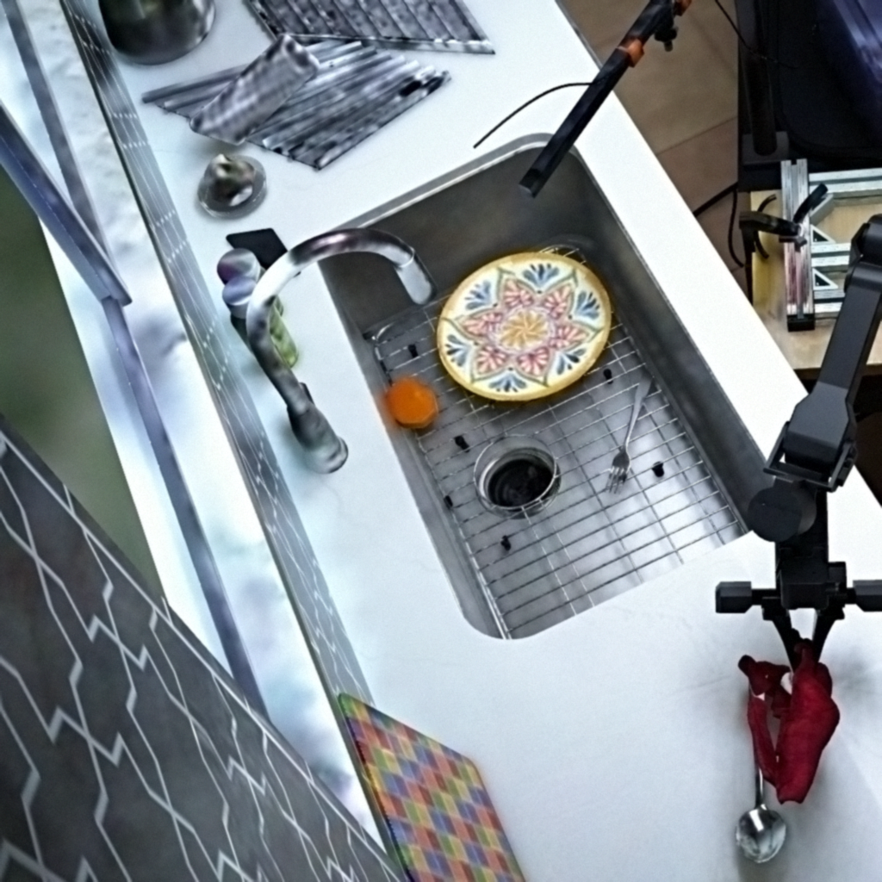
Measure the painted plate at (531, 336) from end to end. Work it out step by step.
True span: about 26.3 cm
Edge pixels: (437, 326), (610, 326)
Apparent span = 610 - 437 = 173 px
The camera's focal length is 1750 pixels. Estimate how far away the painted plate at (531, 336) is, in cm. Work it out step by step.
Distance from the camera = focal length * true span / apparent span = 1750 * 26.3 / 173 = 266.0 cm
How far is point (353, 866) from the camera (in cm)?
140.2
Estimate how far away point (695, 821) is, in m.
1.95
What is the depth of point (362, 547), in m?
2.23
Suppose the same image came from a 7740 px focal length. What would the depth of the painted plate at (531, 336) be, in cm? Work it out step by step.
Distance from the camera = focal length * true span / apparent span = 7740 * 26.3 / 173 = 1176.7 cm
